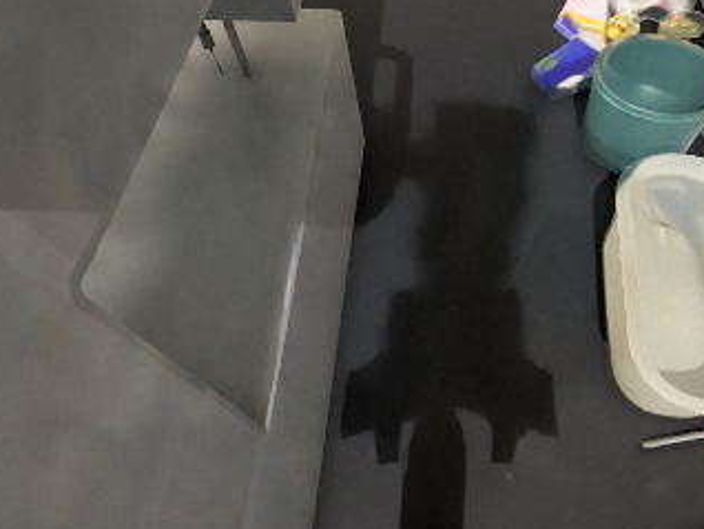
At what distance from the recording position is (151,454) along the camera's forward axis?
0.12 metres

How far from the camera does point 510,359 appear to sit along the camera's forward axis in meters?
0.28

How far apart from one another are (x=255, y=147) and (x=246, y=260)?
79 millimetres

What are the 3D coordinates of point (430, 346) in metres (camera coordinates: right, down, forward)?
(0.062, 0.063, 0.296)

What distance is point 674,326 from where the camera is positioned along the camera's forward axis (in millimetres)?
265

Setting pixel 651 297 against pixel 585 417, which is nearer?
pixel 585 417

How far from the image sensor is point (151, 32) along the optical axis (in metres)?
0.14

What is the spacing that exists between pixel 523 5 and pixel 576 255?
356 mm

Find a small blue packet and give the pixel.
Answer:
[578, 71]

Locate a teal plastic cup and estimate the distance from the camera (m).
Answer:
[634, 74], 0.387 m

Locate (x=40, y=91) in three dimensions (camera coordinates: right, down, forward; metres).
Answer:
(-0.053, -0.028, 0.106)

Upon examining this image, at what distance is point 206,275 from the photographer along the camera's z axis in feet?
0.79

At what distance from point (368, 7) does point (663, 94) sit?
1.115 feet

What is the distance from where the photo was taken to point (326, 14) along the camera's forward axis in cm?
35.8

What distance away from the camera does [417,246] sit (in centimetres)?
35.4

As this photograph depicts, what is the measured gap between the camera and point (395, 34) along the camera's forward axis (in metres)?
0.54

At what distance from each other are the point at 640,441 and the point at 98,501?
276 mm
